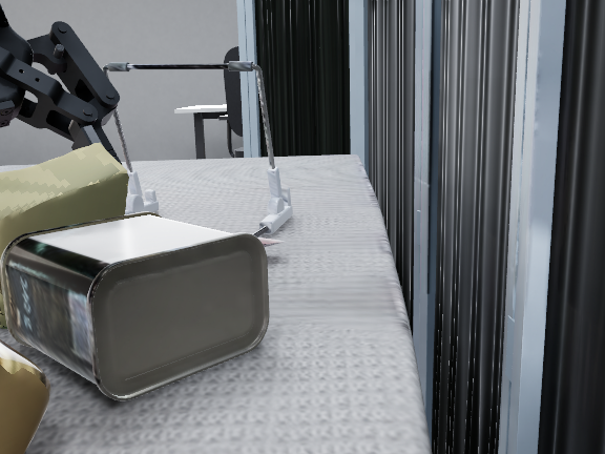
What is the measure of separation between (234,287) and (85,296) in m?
0.069

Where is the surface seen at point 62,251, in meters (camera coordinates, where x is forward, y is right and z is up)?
(0.264, -0.101, -0.010)

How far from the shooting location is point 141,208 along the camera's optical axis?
0.603 meters

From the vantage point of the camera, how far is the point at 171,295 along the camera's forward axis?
25.8 cm

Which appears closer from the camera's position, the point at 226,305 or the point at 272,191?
the point at 226,305

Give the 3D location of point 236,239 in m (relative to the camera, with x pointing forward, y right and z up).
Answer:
(0.280, -0.029, -0.005)

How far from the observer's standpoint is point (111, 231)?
0.297 metres

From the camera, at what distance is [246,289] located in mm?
287

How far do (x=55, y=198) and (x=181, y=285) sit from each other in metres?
0.081

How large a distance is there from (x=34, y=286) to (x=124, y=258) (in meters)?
0.048

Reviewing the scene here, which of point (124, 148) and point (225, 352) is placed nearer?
point (225, 352)

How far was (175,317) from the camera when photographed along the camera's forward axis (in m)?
0.261

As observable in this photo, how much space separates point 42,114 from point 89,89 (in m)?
0.030

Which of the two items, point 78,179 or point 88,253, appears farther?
point 78,179

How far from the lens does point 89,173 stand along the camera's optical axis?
0.307 m

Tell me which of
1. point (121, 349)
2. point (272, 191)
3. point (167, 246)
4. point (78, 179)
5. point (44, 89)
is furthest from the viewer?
point (272, 191)

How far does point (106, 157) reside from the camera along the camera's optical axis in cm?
31.8

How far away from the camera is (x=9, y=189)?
29.0 centimetres

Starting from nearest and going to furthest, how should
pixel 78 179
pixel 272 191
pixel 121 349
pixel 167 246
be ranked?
pixel 121 349 → pixel 167 246 → pixel 78 179 → pixel 272 191

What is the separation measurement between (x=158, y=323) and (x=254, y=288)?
5.3 centimetres

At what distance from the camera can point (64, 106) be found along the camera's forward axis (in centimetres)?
34.5

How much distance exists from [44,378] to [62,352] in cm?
5.1

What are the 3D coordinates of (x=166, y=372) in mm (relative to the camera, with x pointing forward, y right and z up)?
(262, -56, -60)
